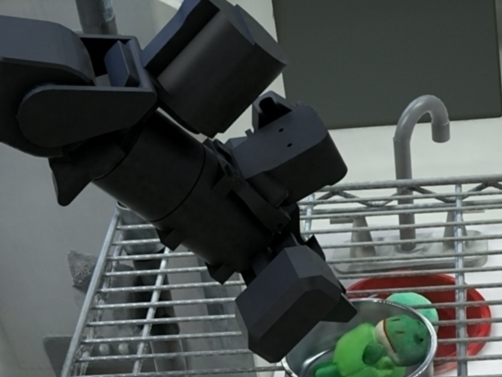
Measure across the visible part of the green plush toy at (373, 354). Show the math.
Actual span ≈ 7.7 cm
Endpoints: (312, 369), (428, 342)
Apparent span = √((428 − 312)² + (369 − 342)²) = 119 px
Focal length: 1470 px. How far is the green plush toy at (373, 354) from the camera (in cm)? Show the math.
Distance = focal length × actual span ÷ apparent span = 1470 × 7.7 ÷ 119 = 95.1 cm
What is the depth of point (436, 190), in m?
2.490
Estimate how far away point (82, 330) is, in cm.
101.5
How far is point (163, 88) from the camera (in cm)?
82.1
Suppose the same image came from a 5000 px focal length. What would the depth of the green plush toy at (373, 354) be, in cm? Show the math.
Distance = focal length × actual span ÷ apparent span = 5000 × 7.7 ÷ 119 = 323.5 cm
